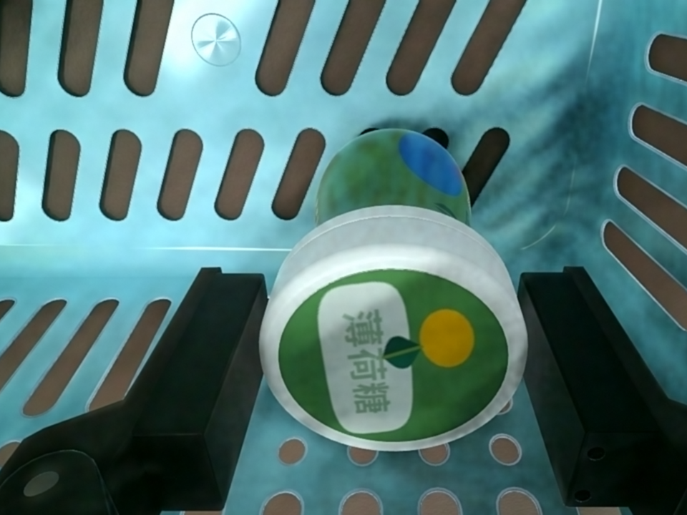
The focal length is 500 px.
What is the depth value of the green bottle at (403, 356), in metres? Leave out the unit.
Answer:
0.098
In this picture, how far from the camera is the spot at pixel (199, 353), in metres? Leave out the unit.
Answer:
0.093
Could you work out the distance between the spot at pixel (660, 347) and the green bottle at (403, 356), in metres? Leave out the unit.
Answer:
0.081
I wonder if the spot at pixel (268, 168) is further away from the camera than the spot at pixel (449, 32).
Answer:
yes
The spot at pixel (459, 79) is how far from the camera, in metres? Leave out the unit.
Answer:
0.167
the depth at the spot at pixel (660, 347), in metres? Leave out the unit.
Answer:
0.130
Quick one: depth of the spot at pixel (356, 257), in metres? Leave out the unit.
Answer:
0.088
